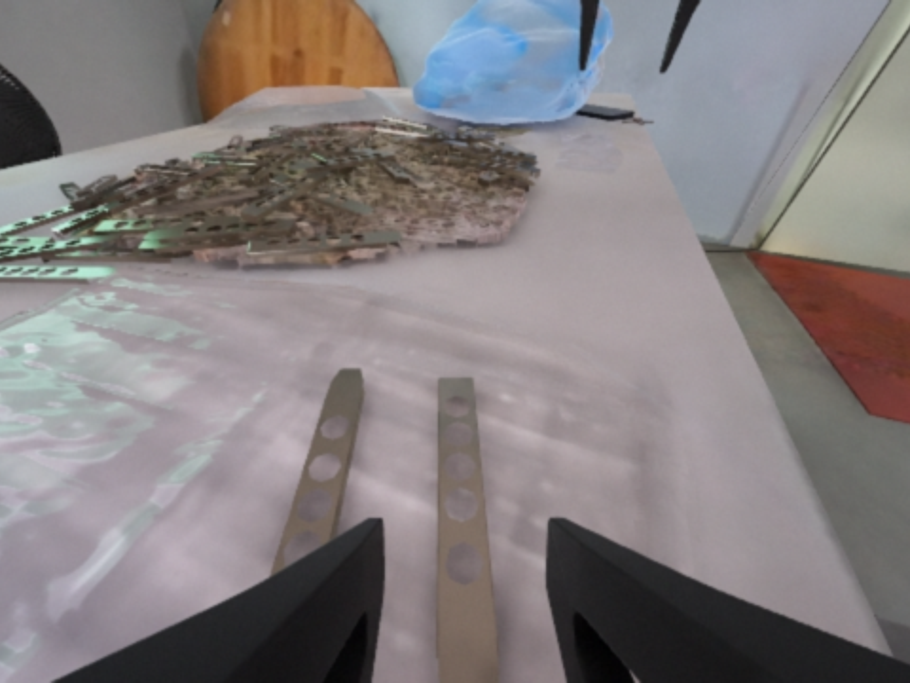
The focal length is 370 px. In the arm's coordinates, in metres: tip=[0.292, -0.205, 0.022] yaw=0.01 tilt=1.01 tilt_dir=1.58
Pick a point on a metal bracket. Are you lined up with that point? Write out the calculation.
Metal bracket: at (457, 611)
Spot straight below the gripper: (461, 630)
Error right in the image ≈ -0.001 m
Error up in the image ≈ 0.004 m
Image right, in the arm's axes = (cos(yaw), sin(yaw)) = (cos(0.01), sin(0.01)) = (1.000, 0.010)
Image up, in the arm's axes = (-sin(yaw), cos(yaw)) = (-0.010, 1.000)
Move = error right · image right + error up · image up = -0.001 · (1.000, 0.010) + 0.004 · (-0.010, 1.000) = (-0.001, 0.004) m
Target = tip + move = (0.292, -0.205) + (-0.001, 0.004) = (0.291, -0.201) m
Length of the move = √((-0.001)² + 0.004²) = 0.004 m
Lined up (within 0.02 m)? 0.004 < 0.02, so yes
